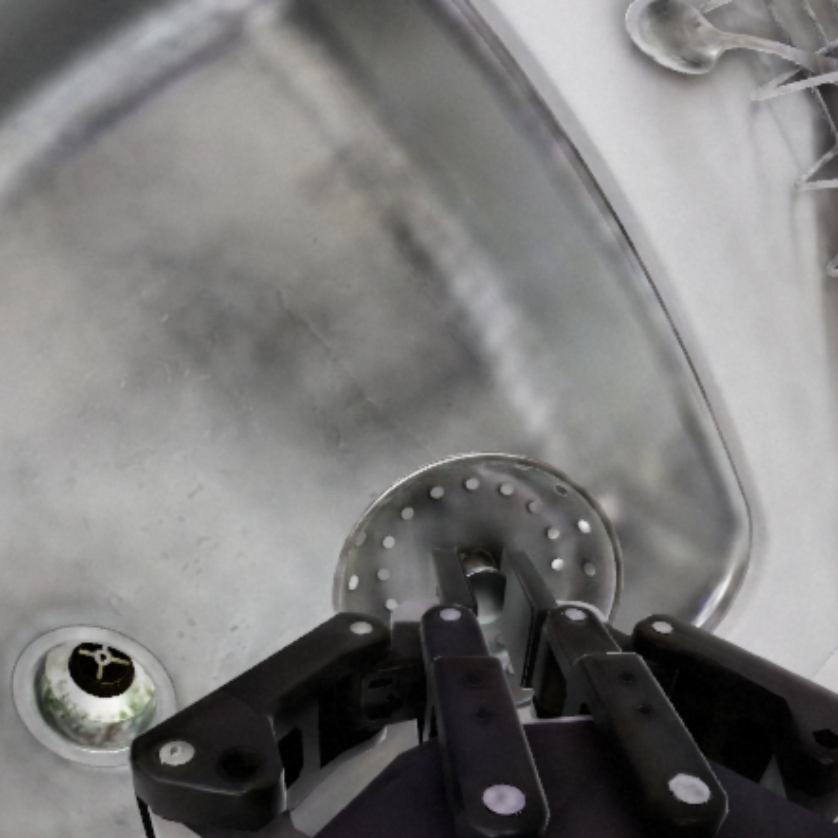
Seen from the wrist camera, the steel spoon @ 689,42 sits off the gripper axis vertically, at 19.8 cm up.
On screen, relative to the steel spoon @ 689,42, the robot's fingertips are lower.
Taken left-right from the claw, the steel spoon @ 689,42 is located 10.0 cm to the right.
